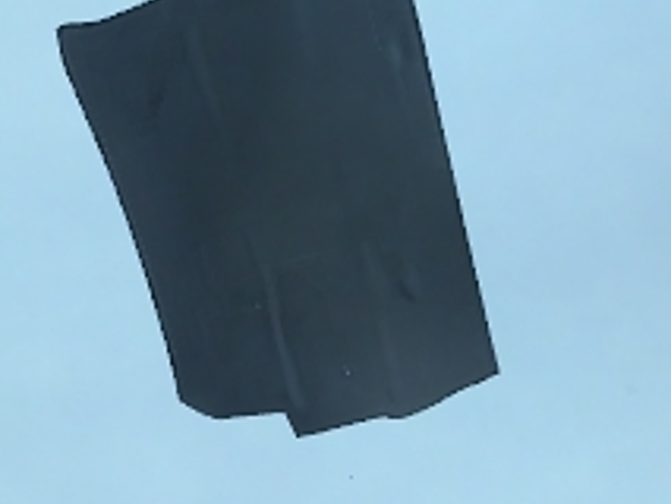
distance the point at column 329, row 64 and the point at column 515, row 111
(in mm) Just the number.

28

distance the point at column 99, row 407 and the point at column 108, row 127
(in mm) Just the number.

50

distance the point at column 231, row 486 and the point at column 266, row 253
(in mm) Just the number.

45

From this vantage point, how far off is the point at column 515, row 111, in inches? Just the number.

6.5

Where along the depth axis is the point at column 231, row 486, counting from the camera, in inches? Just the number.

7.5

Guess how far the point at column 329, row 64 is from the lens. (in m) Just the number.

0.162

